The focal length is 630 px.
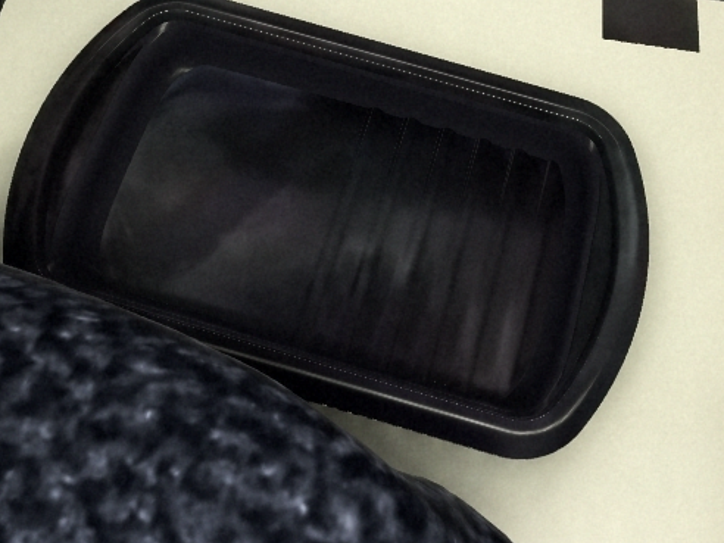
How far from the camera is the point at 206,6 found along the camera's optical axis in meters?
0.27

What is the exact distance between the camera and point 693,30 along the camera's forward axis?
302 millimetres

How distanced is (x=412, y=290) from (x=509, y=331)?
0.148 ft

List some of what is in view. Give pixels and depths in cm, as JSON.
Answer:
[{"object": "black ribbed tray", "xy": [399, 236], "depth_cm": 27.7}]

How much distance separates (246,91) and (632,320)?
198 mm

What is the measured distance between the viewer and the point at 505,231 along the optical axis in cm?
27.6

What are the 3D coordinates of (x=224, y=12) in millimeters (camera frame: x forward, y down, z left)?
(271, -112, 59)

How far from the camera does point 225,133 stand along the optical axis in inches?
11.40

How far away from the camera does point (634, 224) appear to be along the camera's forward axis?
9.74 inches

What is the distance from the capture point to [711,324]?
0.883ft

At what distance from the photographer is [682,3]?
306 millimetres

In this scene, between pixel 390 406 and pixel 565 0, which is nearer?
pixel 390 406

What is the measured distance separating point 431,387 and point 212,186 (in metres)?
0.13

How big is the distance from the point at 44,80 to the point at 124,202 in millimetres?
75

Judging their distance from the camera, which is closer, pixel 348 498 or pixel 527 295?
pixel 348 498

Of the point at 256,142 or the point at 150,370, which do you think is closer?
the point at 150,370

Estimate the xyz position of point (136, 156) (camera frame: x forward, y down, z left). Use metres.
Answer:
(0.288, -0.052, 0.101)

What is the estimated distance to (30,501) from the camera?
0.14m
